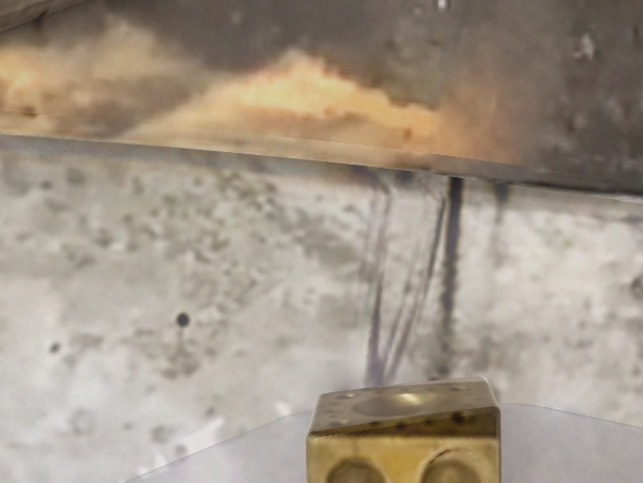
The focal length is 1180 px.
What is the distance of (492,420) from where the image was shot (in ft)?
0.76

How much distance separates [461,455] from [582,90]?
76 mm

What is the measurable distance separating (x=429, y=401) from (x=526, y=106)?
6.3 centimetres

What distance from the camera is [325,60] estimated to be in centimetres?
23.3

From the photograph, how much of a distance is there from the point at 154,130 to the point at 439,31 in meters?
0.06

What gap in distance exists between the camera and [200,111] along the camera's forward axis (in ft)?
0.77

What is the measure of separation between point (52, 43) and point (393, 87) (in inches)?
2.68

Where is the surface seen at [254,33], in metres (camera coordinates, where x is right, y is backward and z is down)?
(-0.013, -0.233, -0.041)

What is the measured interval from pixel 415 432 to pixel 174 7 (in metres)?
0.10

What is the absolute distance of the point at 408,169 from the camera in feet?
0.78

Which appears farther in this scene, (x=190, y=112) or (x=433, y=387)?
(x=433, y=387)

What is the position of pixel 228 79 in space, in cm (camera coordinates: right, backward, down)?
(-1.8, -23.4, -3.2)

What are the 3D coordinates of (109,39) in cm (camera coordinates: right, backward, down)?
(-4.2, -23.3, -4.0)

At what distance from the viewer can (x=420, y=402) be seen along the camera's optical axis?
0.24 m

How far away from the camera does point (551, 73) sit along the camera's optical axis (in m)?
0.23

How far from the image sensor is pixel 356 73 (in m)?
0.23

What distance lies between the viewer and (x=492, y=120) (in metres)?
0.23

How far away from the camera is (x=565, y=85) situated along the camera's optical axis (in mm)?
232
